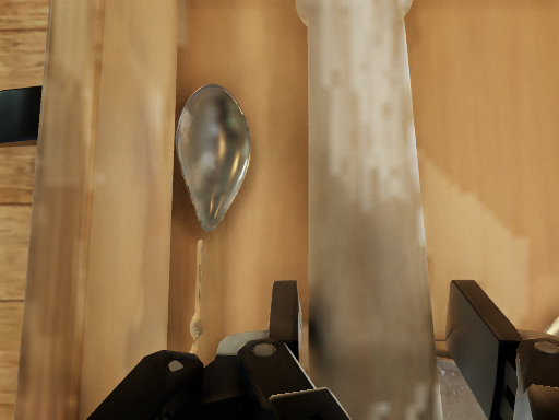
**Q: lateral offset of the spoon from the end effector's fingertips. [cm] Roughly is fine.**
left by 5

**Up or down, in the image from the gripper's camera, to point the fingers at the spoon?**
up

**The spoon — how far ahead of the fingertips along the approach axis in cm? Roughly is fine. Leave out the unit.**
5

